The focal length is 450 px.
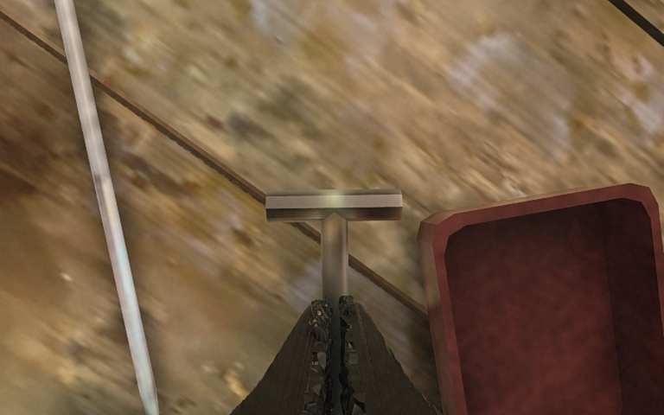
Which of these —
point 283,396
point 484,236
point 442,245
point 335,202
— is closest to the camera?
point 283,396

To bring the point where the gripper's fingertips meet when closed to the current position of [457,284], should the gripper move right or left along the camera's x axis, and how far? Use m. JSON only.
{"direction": "right", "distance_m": 0.049}

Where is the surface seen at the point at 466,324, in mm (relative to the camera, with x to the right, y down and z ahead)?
(53, 46, 177)

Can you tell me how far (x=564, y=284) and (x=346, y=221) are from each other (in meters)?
0.13

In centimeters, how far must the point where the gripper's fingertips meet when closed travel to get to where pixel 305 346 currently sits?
2.5

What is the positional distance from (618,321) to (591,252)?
29mm

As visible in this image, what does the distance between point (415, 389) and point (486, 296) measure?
5.02 inches

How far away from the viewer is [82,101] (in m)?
0.15

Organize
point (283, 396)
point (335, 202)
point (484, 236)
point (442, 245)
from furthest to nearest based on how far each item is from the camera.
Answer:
1. point (484, 236)
2. point (442, 245)
3. point (335, 202)
4. point (283, 396)

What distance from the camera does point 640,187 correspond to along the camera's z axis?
0.15 meters

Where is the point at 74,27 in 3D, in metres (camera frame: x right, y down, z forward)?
(-0.087, -0.061, 0.151)

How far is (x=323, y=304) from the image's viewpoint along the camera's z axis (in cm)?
8.8

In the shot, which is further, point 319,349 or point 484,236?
point 484,236

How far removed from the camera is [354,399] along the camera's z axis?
5.9 cm

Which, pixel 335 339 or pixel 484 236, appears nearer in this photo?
pixel 335 339

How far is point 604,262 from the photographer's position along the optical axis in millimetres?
180

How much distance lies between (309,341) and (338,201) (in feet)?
0.10

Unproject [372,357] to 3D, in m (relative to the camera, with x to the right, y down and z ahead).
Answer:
(0.006, 0.023, 0.069)

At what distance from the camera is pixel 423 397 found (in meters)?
0.06

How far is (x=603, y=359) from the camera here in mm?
182

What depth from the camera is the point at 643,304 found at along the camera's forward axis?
6.46 inches

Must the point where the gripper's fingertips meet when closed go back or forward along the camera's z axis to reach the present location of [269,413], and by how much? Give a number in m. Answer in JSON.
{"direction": "back", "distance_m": 0.043}

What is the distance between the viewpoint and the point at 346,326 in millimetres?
85

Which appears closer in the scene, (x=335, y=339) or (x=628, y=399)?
(x=335, y=339)

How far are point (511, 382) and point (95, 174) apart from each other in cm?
17.6

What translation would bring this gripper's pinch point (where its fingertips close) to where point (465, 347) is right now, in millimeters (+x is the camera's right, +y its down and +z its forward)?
(52, 31, 79)
